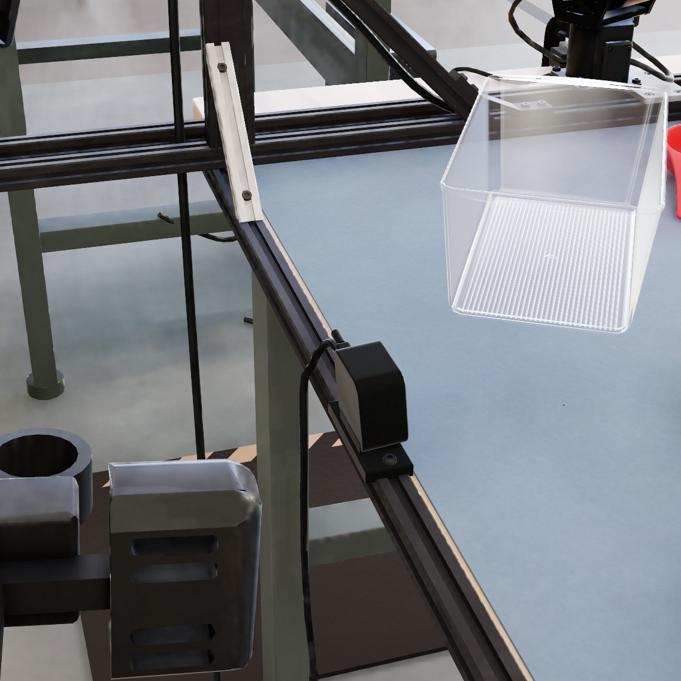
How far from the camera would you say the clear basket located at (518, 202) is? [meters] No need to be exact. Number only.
0.75
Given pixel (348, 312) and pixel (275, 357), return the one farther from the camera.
pixel (275, 357)
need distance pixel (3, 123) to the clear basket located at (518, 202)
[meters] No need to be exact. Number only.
1.43
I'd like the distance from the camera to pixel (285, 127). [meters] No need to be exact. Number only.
1.11
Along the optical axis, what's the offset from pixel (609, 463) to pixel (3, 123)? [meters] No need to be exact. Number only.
1.30
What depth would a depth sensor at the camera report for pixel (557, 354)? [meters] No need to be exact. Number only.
0.79
